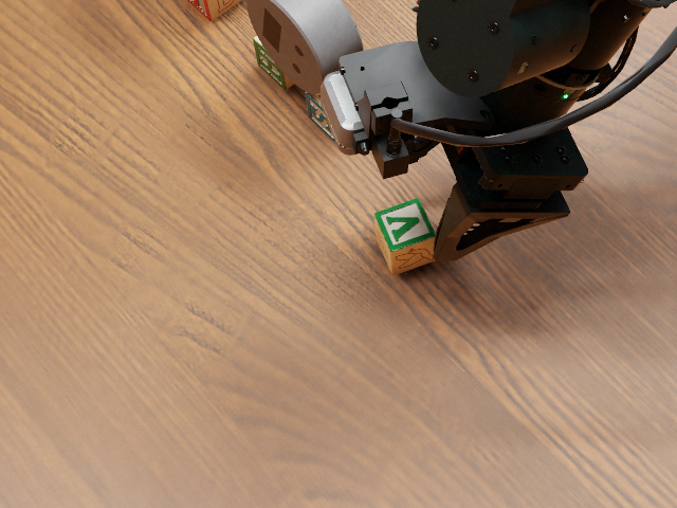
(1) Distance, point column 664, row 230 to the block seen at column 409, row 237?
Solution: Close to 6.2 in.
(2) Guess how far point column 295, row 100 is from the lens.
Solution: About 36.5 in from the camera.
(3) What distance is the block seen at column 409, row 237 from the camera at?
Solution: Roughly 32.9 in from the viewpoint.
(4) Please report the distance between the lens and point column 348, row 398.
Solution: That's 32.4 in.
